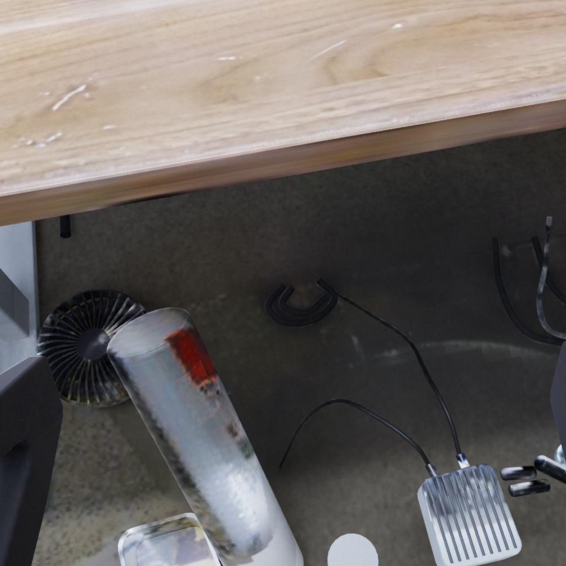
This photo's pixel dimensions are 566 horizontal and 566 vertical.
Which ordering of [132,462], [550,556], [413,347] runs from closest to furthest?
[413,347], [550,556], [132,462]

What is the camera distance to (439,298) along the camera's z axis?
123.2cm

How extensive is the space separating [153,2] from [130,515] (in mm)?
907

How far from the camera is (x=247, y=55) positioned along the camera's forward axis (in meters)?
0.346

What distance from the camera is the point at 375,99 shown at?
1.075 ft

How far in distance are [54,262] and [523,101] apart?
3.744 feet

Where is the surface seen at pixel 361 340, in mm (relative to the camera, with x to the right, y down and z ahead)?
(143, 105, 1201)

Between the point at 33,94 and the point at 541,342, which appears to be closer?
the point at 33,94

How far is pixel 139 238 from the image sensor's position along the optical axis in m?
1.327

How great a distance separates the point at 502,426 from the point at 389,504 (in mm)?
234

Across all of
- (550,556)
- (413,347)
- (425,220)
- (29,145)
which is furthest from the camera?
(425,220)

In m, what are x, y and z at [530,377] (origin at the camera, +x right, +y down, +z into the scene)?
(0.431, 0.165, 1.153)

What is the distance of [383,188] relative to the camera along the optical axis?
53.24 inches

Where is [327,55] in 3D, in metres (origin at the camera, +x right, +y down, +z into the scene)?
(0.023, -0.118, 0.343)

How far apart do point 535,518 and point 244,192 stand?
80.1 centimetres

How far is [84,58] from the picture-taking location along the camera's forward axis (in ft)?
1.151

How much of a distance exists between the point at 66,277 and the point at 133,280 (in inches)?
5.23

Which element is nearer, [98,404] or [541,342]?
[98,404]

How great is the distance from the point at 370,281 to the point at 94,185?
0.973m

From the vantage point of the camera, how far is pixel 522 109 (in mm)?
325

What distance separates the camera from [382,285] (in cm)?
125.1

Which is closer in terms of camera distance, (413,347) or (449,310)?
(413,347)

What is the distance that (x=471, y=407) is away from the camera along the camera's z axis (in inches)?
44.64
